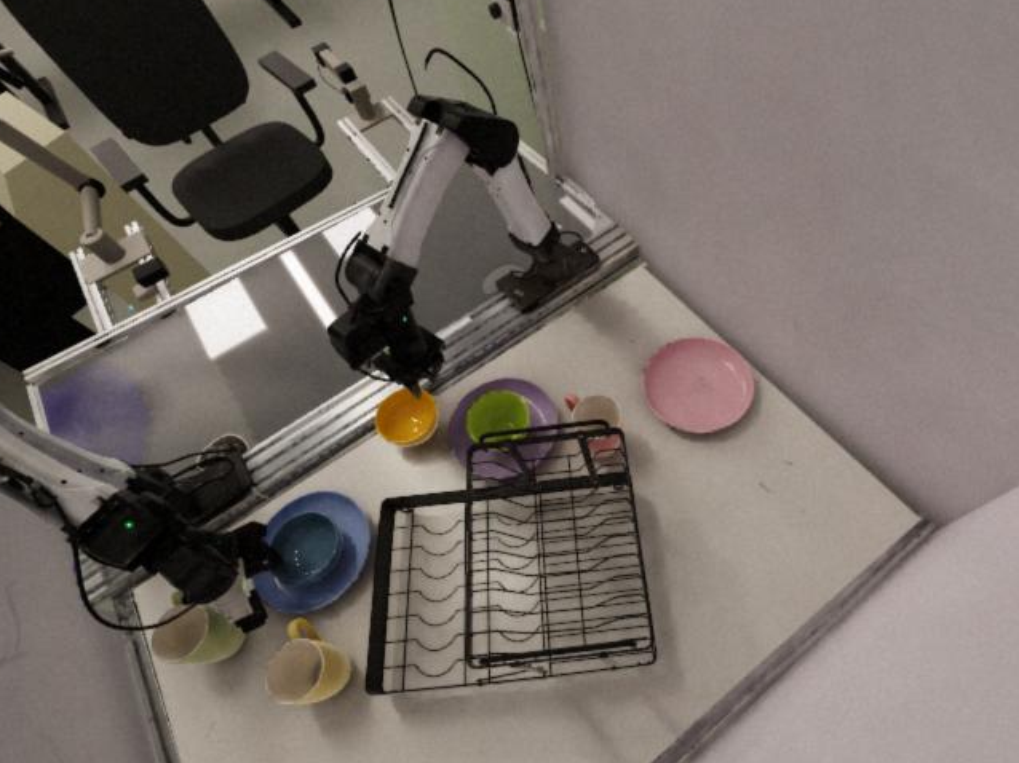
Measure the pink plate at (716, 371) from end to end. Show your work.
Real size ≈ 20.0 cm
Edges: (642, 384), (753, 384)
Apparent size = 753 − 642 = 111 px
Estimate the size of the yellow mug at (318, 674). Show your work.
Real size ≈ 11.0 cm
Edges: (274, 653), (343, 687)
Apparent size = √((343 − 274)² + (687 − 653)²) = 77 px
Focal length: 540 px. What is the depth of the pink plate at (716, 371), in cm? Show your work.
Depth = focal length × real size / apparent size = 540 × 20.0 / 111 = 97.3 cm
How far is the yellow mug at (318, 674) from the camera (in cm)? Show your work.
Depth = focal length × real size / apparent size = 540 × 11.0 / 77 = 77.1 cm
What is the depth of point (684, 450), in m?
0.939
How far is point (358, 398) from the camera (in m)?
1.032
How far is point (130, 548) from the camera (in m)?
0.639
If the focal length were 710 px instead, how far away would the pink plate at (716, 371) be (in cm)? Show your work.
Depth = focal length × real size / apparent size = 710 × 20.0 / 111 = 127.9 cm
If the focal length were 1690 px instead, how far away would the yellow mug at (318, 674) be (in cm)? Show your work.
Depth = focal length × real size / apparent size = 1690 × 11.0 / 77 = 241.4 cm
